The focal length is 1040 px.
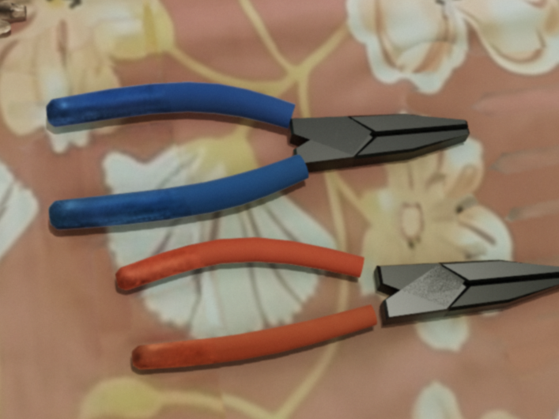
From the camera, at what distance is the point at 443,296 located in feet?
1.208

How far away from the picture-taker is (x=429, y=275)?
0.371 m

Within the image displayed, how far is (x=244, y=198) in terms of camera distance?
375mm

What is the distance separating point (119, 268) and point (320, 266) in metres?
0.071

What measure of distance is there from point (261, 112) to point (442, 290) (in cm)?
9.3

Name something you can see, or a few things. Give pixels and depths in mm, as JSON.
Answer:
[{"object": "orange handled pliers", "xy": [435, 295], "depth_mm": 368}, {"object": "blue handled pliers", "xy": [374, 139], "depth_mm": 389}]

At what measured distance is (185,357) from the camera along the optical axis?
353 millimetres

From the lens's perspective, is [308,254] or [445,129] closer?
[308,254]

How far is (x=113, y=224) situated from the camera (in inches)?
14.58

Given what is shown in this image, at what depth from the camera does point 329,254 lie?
371mm

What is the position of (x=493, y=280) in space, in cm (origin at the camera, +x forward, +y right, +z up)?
(37.3, 7.6, -2.5)

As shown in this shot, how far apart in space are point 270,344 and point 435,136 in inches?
4.00

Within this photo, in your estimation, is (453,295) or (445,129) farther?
(445,129)

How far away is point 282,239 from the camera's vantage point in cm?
37.3

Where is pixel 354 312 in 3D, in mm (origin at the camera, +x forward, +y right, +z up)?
(364, 26, -36)

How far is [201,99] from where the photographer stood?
0.387m
